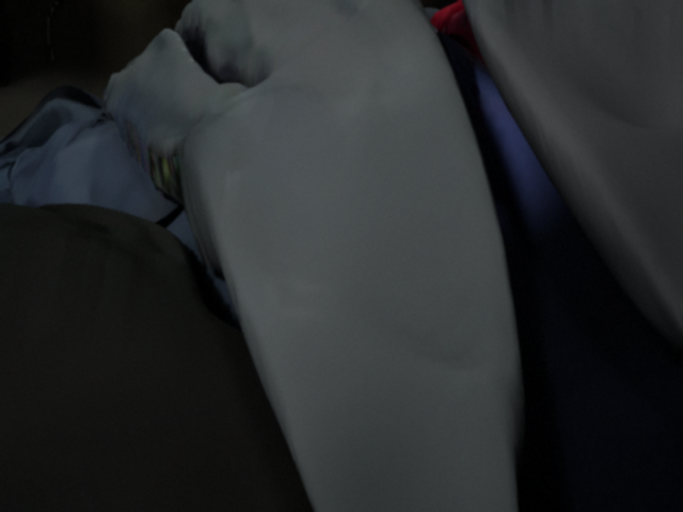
1. Checking: how far is point (513, 399) from my camera right now?
26.4 centimetres.
2. whether point (609, 51) is farther from the viewer than point (508, 289)
Write 1 for yes and 0 for no.
1
3. In the actual world, point (559, 395) is how far from point (508, 289)?
5.0 centimetres.
4. I want to know how far point (358, 250) is from the camera.
27.5 centimetres.
5. If I'm looking through this camera, how far away is point (559, 395)?
29.5 centimetres.
6. How far off is point (609, 51) from point (513, 399)?
14.6 centimetres.
7. From where this photo was taken, how far away is point (591, 51)?
31.4 centimetres.
8. what depth is point (514, 38) at
29.7 centimetres.
